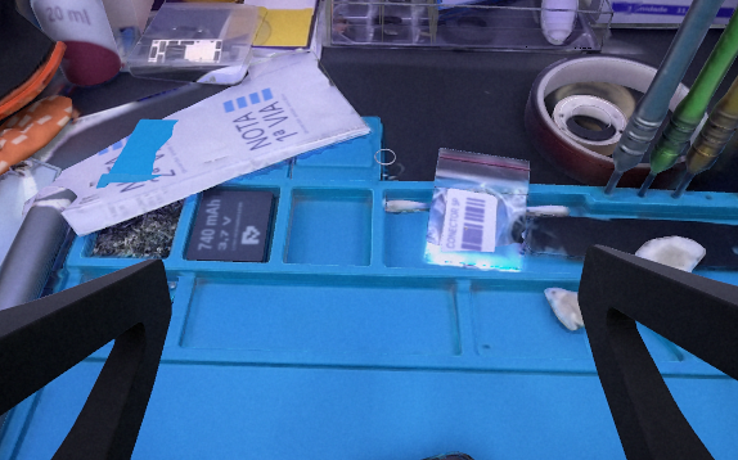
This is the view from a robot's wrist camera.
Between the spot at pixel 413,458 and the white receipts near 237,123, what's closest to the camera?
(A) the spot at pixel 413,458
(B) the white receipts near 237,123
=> A
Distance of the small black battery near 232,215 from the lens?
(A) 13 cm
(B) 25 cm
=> B
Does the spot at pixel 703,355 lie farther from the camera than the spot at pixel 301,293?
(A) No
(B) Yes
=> A
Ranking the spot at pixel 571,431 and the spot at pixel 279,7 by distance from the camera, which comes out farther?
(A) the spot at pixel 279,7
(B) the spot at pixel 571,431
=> A
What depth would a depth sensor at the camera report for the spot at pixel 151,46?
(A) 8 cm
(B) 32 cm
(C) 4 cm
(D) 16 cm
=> B
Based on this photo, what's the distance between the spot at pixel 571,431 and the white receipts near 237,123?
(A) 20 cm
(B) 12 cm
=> A
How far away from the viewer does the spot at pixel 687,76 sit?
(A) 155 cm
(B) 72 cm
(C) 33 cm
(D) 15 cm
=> C
